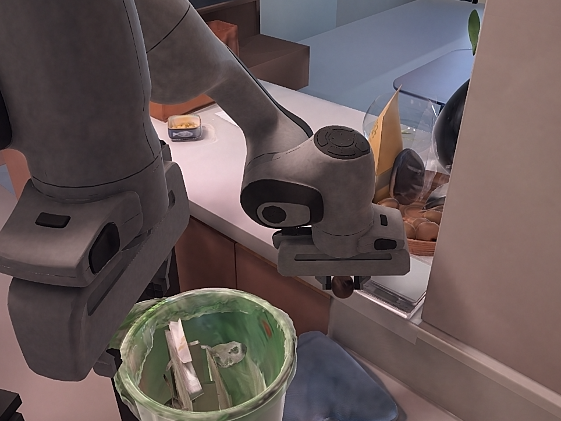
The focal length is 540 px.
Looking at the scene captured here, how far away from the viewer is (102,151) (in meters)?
0.325

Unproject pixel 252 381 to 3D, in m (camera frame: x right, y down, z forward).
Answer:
(-0.043, 0.260, 0.821)

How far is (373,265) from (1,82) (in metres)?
0.613

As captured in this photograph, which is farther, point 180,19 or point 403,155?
point 403,155

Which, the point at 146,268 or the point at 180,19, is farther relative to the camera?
the point at 180,19

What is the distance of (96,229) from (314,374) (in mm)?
702

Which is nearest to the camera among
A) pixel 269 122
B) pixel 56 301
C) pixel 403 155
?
pixel 56 301

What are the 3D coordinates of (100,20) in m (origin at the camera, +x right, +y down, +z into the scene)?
(-0.097, -0.102, 0.290)

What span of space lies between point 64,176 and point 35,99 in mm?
50

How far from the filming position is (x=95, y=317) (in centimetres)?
35.7

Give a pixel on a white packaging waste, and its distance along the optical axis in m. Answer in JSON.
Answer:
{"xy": [185, 380], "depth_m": 0.651}

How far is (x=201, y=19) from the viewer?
595mm

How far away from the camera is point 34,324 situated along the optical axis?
1.077 ft

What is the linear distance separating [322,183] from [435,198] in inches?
19.64

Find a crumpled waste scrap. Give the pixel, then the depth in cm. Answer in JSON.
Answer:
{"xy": [225, 353], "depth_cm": 75.7}

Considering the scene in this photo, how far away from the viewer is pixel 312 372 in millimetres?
950

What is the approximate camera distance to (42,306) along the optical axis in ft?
1.064

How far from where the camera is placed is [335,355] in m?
0.987

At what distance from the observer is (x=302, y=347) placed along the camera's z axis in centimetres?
100.5
